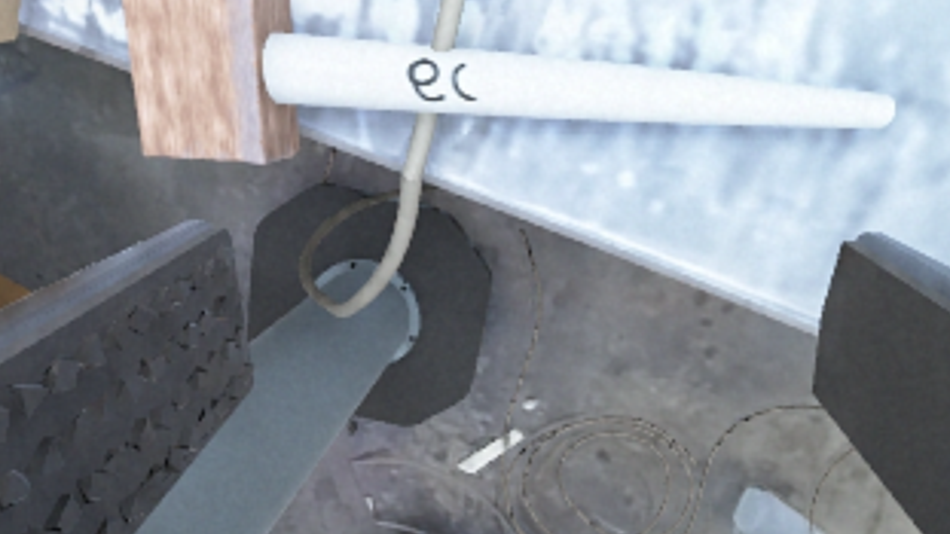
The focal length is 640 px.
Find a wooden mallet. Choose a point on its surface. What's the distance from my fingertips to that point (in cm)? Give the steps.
Where the fingertips would meet: at (537, 313), depth: about 9.2 cm
Wooden mallet: at (203, 93), depth: about 31.8 cm
Forward = object depth - fingertip depth = 31.8 - 9.2 = 22.6 cm
Right of the fingertips: about -17.0 cm
Down from the fingertips: about -10.2 cm
Total distance = sqrt(forward^2 + right^2 + down^2) = sqrt(22.6^2 + (-17.0)^2 + (-10.2)^2) = 30.1 cm
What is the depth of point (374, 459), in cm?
134.6
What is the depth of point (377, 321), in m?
1.03
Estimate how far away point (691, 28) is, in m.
0.34
